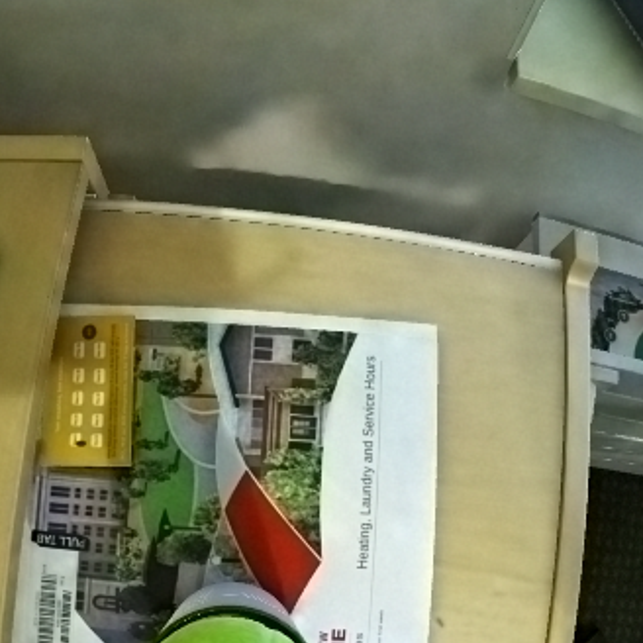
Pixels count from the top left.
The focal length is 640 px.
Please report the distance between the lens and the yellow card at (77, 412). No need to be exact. Close to 0.34 metres.
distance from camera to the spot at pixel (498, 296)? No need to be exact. It's about 0.41 metres away.
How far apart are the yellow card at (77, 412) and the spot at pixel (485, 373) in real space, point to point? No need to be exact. Somewhere around 0.25 metres.
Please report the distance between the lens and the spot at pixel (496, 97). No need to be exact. 0.41 metres.
